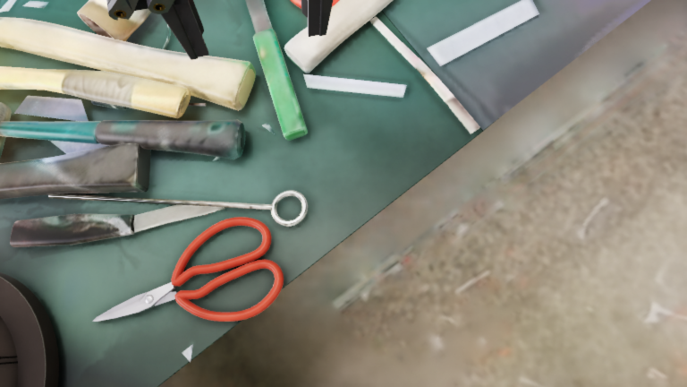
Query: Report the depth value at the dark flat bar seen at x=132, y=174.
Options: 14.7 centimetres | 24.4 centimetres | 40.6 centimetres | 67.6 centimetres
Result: 40.6 centimetres
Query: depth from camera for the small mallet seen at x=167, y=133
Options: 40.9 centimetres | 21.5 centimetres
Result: 40.9 centimetres
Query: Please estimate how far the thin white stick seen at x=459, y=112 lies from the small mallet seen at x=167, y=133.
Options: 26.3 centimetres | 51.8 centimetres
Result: 26.3 centimetres
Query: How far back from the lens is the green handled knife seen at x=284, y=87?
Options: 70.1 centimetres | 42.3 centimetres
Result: 42.3 centimetres
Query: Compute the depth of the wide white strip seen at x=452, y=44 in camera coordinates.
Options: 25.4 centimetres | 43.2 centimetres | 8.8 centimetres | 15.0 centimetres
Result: 43.2 centimetres
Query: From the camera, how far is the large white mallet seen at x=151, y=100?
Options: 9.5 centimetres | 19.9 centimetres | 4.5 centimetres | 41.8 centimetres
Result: 41.8 centimetres
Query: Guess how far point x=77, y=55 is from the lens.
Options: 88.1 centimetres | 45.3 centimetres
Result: 45.3 centimetres
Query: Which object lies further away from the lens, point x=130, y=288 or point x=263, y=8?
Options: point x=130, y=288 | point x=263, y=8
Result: point x=263, y=8
